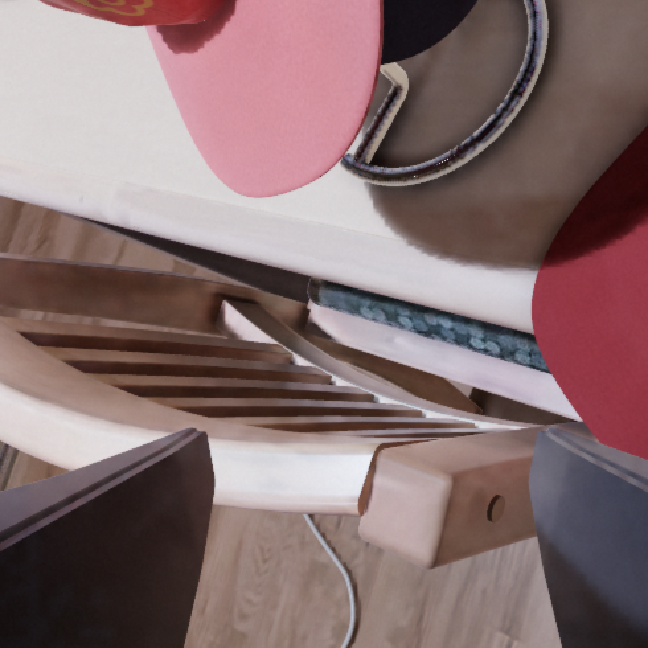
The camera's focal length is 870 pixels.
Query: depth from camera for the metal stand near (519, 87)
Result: I'd say 39.7 centimetres.
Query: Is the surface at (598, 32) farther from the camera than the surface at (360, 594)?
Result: No.
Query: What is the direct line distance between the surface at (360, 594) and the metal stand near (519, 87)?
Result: About 101.9 centimetres apart.
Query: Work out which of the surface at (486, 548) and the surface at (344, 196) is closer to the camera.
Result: The surface at (486, 548).
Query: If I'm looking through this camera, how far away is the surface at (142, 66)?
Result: 58.2 centimetres, roughly.
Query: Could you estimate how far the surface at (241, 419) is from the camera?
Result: It's roughly 44.4 centimetres from the lens.
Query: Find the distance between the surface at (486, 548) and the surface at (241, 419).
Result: That's roughly 17.2 centimetres.
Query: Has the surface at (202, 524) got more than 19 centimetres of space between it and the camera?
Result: No.
